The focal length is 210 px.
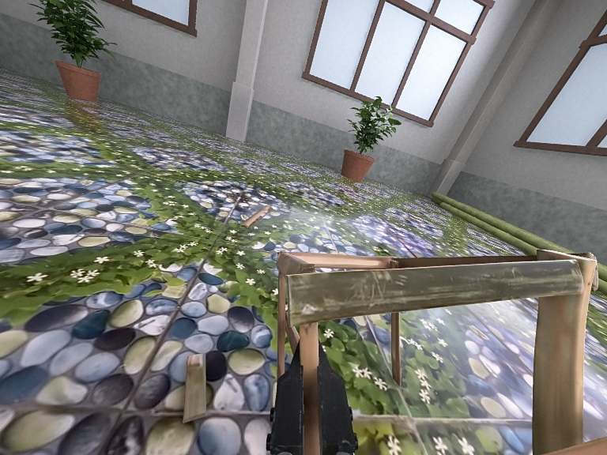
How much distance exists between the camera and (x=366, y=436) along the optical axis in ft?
0.99

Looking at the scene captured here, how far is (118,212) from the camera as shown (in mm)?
601

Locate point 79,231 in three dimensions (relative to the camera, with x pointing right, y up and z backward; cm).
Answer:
(-52.0, -0.8, -49.1)

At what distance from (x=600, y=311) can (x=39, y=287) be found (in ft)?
6.69

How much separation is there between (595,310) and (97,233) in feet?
6.67

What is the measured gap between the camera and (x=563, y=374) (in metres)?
0.16

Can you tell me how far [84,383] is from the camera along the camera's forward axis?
26.4 centimetres

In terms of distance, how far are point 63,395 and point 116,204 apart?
1.779 feet

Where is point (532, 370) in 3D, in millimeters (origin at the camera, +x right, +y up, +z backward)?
(568, -354, -525)

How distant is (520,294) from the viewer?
0.457 feet

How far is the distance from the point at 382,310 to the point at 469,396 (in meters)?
0.49

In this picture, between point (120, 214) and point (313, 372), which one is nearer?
point (313, 372)

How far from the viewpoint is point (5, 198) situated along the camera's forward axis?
514 mm

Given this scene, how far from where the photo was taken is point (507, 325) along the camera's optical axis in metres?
0.67

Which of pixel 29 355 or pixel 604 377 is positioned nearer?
pixel 29 355

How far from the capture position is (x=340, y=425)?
0.09m

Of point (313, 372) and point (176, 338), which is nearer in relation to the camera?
point (313, 372)
